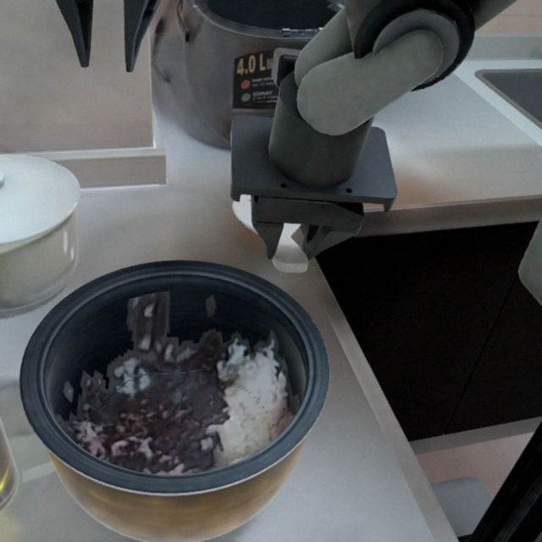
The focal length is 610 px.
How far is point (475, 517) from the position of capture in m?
1.186

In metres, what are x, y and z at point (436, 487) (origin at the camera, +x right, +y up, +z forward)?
(0.336, -0.440, 1.233)

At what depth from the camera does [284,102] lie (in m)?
0.336

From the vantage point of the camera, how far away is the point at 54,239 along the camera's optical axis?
2.094 ft

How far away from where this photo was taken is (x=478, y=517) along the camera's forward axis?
3.887 ft

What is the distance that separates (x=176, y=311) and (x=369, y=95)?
0.344m

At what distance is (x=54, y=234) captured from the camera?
0.635 meters

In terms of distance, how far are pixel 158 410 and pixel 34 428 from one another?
6.90 inches

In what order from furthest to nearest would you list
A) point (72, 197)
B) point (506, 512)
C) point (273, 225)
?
point (506, 512) > point (72, 197) > point (273, 225)

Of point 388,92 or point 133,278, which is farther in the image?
point 133,278

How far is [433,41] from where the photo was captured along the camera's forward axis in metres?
0.278

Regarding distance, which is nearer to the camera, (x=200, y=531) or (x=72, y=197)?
(x=200, y=531)

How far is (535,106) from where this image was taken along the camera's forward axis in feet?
4.867

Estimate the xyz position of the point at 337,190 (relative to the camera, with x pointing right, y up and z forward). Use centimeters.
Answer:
(4.0, 4.8, 36.5)

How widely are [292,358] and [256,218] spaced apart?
0.201 m

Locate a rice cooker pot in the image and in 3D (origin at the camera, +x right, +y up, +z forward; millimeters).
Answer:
(146, 325), at (-120, -53, 587)

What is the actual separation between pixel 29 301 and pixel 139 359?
158 millimetres

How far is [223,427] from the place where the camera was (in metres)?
0.567
